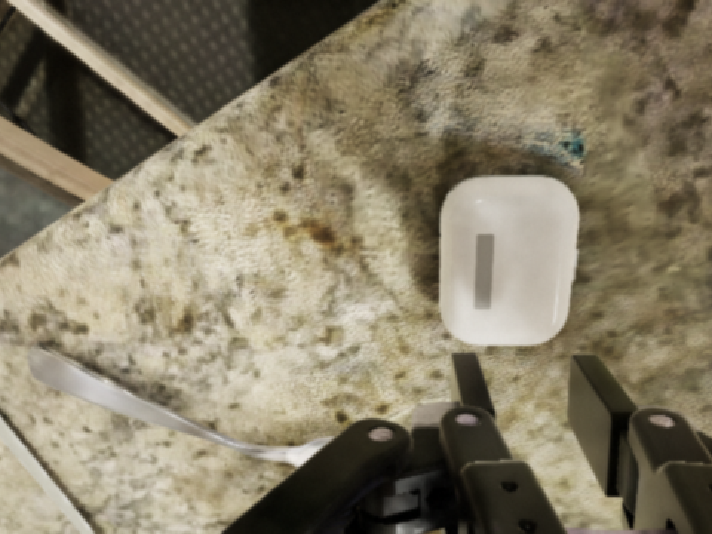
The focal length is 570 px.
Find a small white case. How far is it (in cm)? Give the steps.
Position in the image: (493, 257)
Endpoints: (508, 175), (508, 345)
Apparent size = 345 − 175 = 170 px
Actual size ≈ 5.8 cm
Depth = focal length × actual size / apparent size = 570 × 5.8 / 170 = 19.4 cm
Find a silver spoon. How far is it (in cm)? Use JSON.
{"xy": [107, 393], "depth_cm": 22.5}
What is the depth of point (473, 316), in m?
0.19
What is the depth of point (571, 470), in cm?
24.2
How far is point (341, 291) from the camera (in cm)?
21.2
